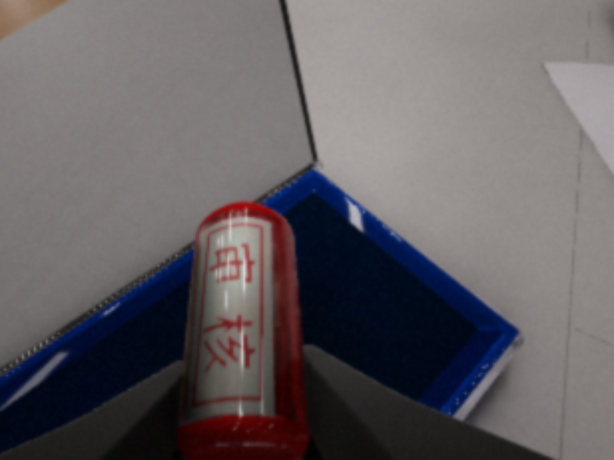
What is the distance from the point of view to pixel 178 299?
0.408 feet

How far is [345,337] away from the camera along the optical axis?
4.89 inches

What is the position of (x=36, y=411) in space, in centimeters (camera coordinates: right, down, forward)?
(-6.9, 4.6, 10.3)

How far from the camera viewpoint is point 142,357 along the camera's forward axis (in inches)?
4.48

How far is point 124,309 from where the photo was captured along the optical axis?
0.12 metres

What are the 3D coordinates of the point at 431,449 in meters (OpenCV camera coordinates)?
(0.009, 0.016, 0.033)

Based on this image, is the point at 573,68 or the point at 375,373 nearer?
the point at 375,373

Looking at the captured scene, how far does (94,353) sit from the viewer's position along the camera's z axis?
0.370ft

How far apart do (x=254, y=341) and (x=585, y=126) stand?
8.39 inches

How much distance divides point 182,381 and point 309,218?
0.09m

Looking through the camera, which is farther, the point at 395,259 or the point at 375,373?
the point at 395,259

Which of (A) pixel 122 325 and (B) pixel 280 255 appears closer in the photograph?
(B) pixel 280 255

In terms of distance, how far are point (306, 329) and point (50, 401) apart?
0.07 meters

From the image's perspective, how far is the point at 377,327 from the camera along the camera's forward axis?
12.7cm

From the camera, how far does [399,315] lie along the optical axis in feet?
0.43

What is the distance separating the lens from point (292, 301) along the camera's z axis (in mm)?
71

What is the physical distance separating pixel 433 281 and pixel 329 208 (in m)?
0.04
